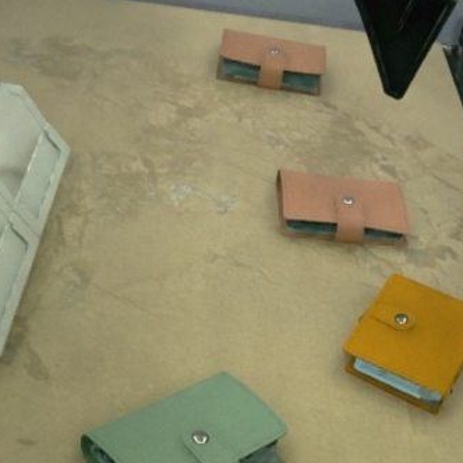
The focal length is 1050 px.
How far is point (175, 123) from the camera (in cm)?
95.5
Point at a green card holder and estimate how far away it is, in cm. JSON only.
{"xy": [181, 452], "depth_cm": 62.4}
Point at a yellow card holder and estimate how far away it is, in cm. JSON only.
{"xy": [409, 331], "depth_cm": 75.5}
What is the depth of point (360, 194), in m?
0.881
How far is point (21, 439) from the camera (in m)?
0.646
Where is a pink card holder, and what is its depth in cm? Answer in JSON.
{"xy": [357, 222], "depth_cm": 84.8}
